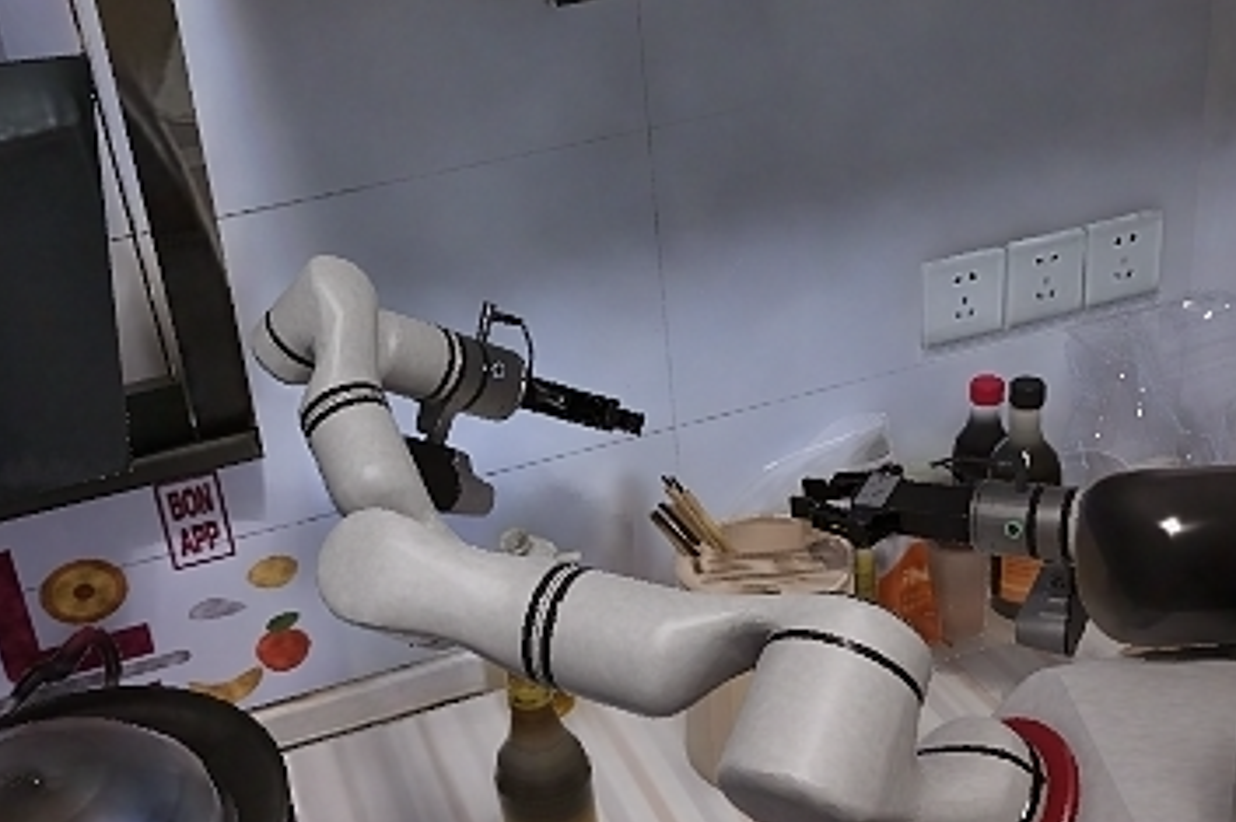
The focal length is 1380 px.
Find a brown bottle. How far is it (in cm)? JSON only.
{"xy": [561, 809], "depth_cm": 108.8}
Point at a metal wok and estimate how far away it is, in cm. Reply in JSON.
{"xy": [257, 788], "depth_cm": 111.6}
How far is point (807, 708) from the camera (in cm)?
64.9
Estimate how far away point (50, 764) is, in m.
1.063
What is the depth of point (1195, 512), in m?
0.676
